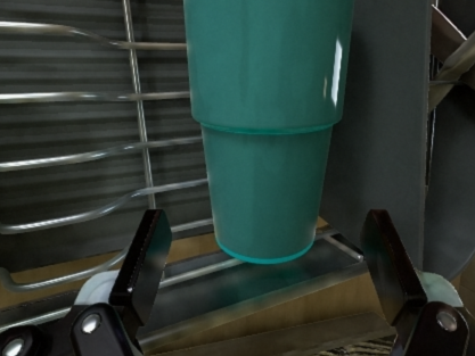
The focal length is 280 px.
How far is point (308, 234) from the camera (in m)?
0.157
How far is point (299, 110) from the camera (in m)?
0.120
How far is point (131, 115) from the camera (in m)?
0.189
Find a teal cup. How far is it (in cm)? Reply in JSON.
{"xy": [259, 40], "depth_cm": 11.0}
